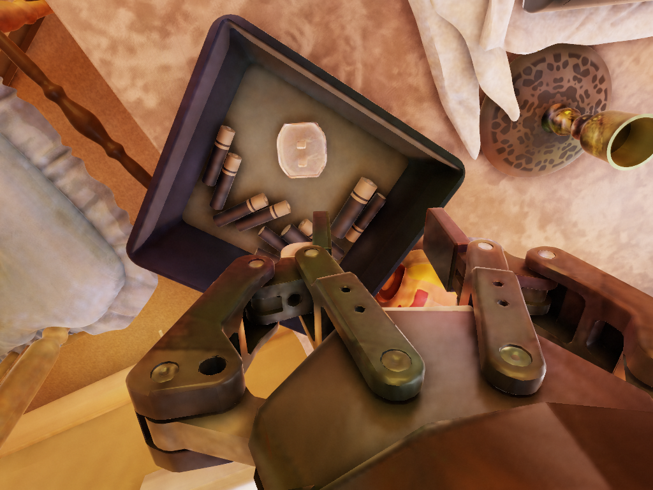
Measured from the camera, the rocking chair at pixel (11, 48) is 20.3 inches away.
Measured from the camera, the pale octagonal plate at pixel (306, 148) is 10.6 inches away.
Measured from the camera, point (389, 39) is 9.6 inches away.
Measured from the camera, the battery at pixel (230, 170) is 10.5 inches away.
